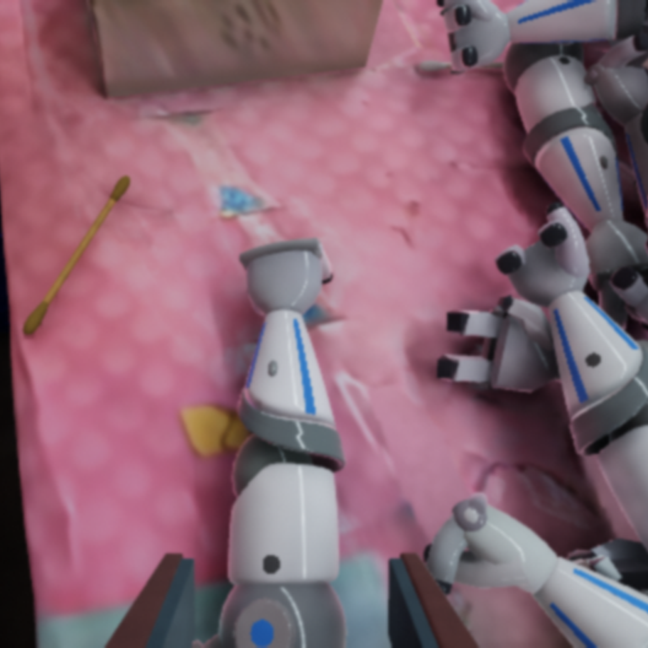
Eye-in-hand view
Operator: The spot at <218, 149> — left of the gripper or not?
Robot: Yes.
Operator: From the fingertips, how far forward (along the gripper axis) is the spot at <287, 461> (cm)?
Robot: Roughly 2.9 centimetres ahead of the tips.
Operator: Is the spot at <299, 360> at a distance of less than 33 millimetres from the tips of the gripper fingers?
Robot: No.
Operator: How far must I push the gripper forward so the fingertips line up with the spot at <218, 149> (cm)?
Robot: Around 12.5 centimetres to go.
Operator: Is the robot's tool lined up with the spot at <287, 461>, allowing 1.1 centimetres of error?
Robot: No.
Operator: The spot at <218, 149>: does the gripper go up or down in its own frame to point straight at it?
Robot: Go up.
